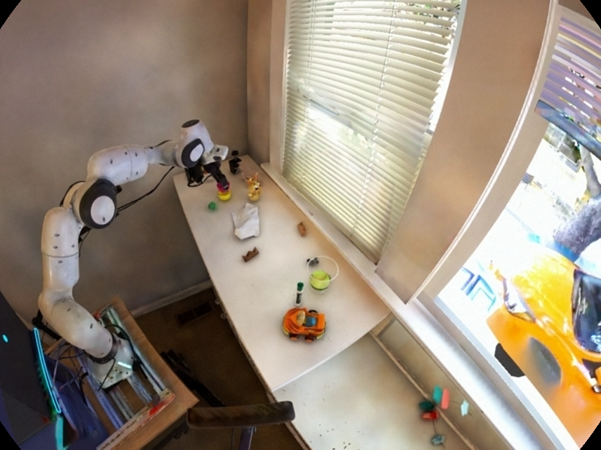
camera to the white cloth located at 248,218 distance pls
Around 97.1 cm
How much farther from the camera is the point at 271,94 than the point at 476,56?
Around 64.6 cm
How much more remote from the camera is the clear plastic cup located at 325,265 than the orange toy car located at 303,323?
Around 10.6 cm
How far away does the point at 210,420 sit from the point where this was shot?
Around 27.5 cm
